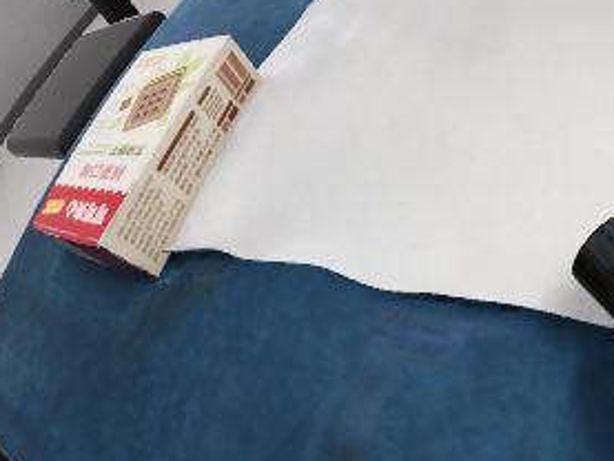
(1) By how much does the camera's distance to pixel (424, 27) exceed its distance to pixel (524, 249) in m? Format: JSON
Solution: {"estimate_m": 0.095}
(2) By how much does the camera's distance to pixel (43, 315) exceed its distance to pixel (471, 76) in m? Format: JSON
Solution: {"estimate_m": 0.103}
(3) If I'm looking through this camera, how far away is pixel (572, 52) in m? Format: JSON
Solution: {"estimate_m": 0.215}
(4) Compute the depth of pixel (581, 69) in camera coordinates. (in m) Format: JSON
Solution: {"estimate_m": 0.207}
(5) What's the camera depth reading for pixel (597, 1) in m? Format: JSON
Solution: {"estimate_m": 0.226}
